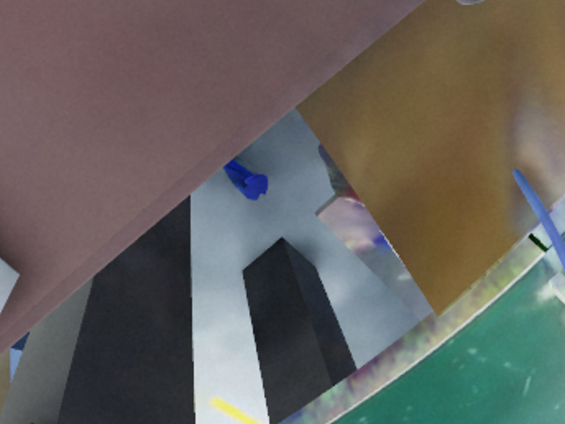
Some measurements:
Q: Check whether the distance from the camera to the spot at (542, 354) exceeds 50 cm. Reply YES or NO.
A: NO
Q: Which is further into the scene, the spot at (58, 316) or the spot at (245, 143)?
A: spot at (58, 316)
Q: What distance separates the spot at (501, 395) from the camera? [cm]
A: 35.5
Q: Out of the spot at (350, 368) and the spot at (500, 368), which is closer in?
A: spot at (500, 368)
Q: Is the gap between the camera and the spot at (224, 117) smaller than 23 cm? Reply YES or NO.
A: YES
